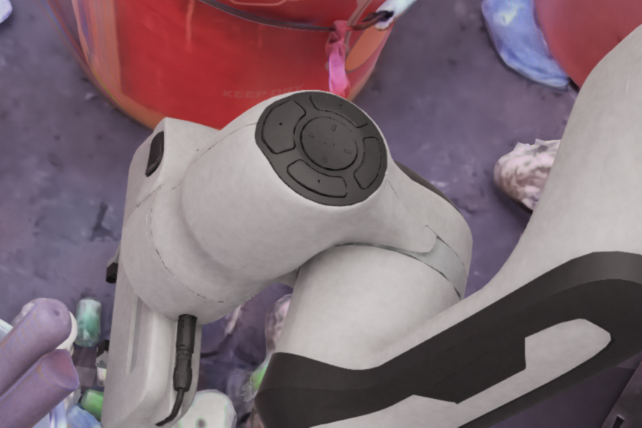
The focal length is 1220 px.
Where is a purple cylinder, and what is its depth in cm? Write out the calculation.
Position in the image: (49, 391)
Opposite edges: (15, 385), (45, 415)
Size in pixels = sqrt((45 - 15)^2 + (415 - 385)^2) = 42 px
True size: about 2.5 cm
Distance from the camera = focal length * true size / size in pixels = 1220 * 2.5 / 42 = 72.6 cm
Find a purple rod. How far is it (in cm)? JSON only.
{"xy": [40, 329], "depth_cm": 69.3}
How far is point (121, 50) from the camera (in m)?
0.893
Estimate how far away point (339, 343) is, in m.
0.634
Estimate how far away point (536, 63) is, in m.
1.025
